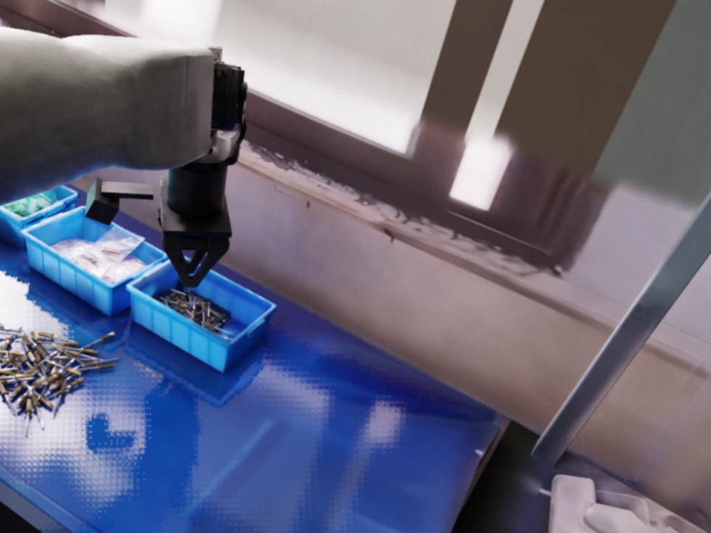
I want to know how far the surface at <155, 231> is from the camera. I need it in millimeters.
945 mm

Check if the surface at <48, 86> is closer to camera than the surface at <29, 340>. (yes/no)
Yes

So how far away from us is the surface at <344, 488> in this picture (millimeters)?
667 mm

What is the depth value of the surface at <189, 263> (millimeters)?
750 mm

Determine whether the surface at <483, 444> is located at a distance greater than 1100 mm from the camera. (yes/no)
No

